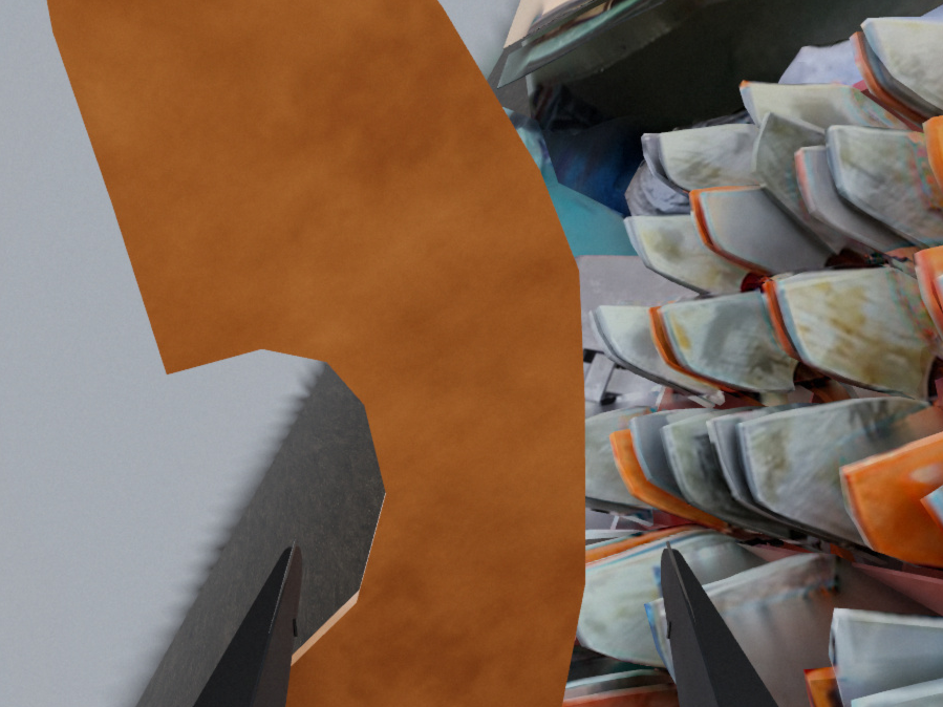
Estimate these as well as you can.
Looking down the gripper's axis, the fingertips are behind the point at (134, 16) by 44mm.
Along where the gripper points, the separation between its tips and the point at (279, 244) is 30mm.
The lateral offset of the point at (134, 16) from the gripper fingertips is 50mm left.
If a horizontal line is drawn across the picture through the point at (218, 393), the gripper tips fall below it.
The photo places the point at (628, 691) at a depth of 322mm.
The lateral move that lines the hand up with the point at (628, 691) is 69mm right.
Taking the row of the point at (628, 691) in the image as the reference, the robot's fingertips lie above it.
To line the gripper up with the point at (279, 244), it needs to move 31mm left.
